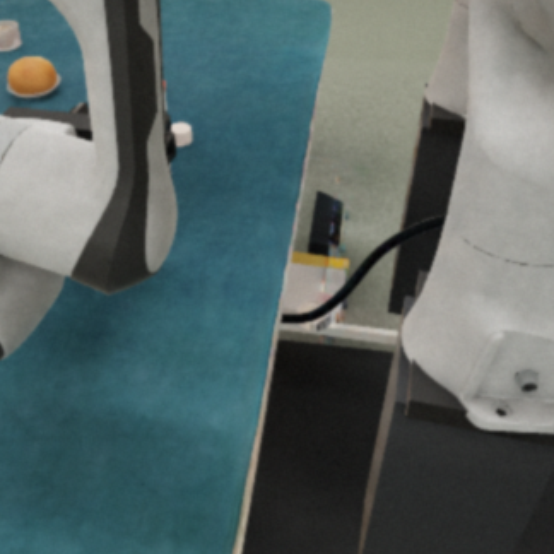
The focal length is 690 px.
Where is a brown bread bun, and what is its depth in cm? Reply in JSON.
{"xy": [29, 69], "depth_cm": 106.6}
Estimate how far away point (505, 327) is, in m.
0.52
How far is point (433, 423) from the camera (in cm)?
60.2
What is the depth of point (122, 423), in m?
0.59
